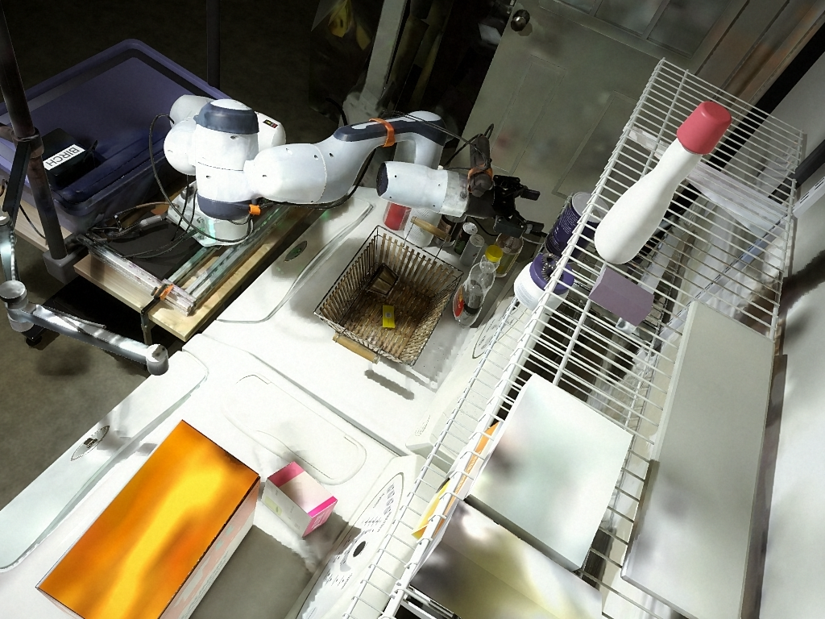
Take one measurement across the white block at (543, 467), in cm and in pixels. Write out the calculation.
True size ≈ 12.5 cm
Edge pixels: (493, 441), (609, 502)
Apparent size = √((609 - 493)² + (502 - 441)²) = 131 px
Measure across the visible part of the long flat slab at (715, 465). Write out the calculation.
True size ≈ 12.6 cm
Edge pixels: (652, 449), (758, 476)
Apparent size = √((758 - 652)² + (476 - 449)²) = 109 px
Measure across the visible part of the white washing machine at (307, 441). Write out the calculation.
True size ≈ 33.1 cm
Edge pixels: (227, 386), (355, 475)
Apparent size = √((355 - 227)² + (475 - 386)²) = 156 px
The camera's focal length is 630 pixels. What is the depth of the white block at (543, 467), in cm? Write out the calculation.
Depth = focal length · true size / apparent size = 630 · 12.5 / 131 = 60.1 cm
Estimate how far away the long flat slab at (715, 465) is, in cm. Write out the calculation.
Depth = focal length · true size / apparent size = 630 · 12.6 / 109 = 72.8 cm
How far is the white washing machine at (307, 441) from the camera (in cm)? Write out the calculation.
Depth = focal length · true size / apparent size = 630 · 33.1 / 156 = 133.7 cm
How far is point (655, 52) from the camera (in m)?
2.197
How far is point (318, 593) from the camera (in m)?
1.112
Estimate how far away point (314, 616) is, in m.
1.061
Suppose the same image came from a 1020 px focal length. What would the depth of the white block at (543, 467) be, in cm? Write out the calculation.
Depth = focal length · true size / apparent size = 1020 · 12.5 / 131 = 97.3 cm
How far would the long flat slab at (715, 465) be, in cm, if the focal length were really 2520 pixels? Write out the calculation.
Depth = focal length · true size / apparent size = 2520 · 12.6 / 109 = 291.3 cm
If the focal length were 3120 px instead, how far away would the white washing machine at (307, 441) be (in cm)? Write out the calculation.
Depth = focal length · true size / apparent size = 3120 · 33.1 / 156 = 662.0 cm
